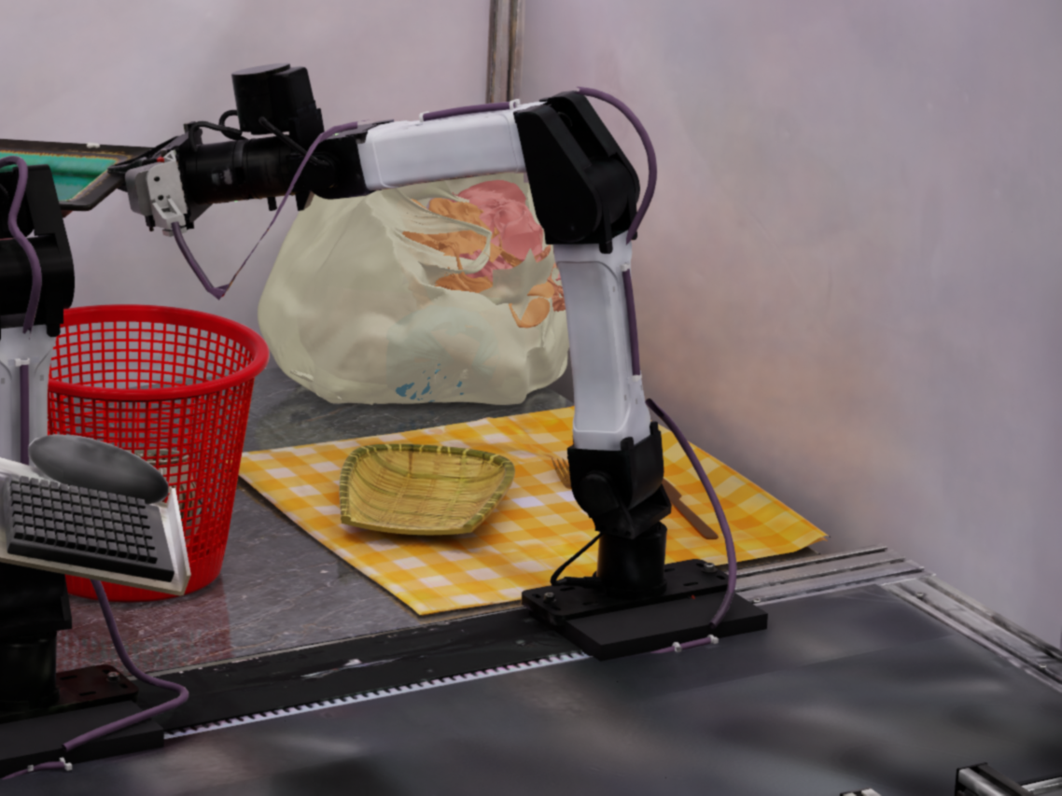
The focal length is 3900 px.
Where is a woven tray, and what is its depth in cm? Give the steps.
Position in the image: (441, 476)
Edges: (338, 489), (508, 489)
Size in pixels = 508 - 338 = 170 px
Physical size ≈ 16.5 cm
Distance = focal length * physical size / size in pixels = 3900 * 16.5 / 170 = 378.5 cm
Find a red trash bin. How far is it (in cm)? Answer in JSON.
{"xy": [211, 559], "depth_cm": 361.8}
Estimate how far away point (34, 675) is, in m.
3.28
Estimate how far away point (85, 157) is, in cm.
381.8
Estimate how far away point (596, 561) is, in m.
3.72
